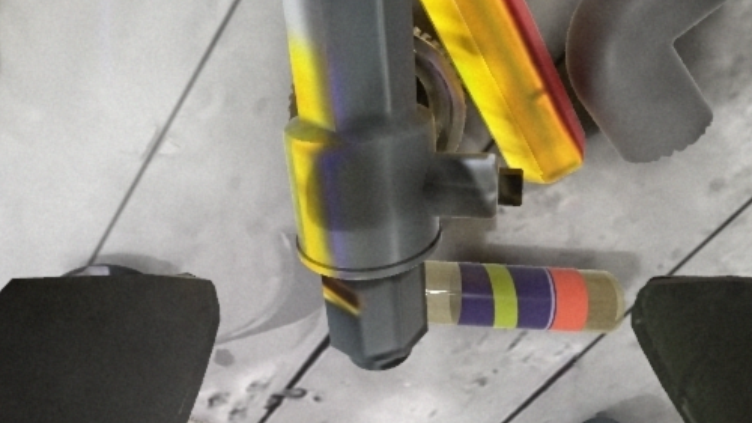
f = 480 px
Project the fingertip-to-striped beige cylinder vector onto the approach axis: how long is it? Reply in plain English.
About 56 millimeters along the axis.

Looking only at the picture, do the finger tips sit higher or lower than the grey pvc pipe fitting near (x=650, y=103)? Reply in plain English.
The finger tips are lower in the picture.

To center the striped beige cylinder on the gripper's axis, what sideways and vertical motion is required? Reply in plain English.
It needs 33 millimeters right and 57 millimeters down.

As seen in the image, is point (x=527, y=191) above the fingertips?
Yes.

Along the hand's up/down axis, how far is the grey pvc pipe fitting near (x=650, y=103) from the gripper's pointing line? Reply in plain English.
11 millimeters up in the tool frame.

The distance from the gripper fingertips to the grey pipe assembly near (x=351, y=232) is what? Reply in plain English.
Estimated at 29 millimeters.

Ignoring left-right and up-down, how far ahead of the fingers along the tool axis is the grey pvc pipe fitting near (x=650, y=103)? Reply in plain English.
56 millimeters more.

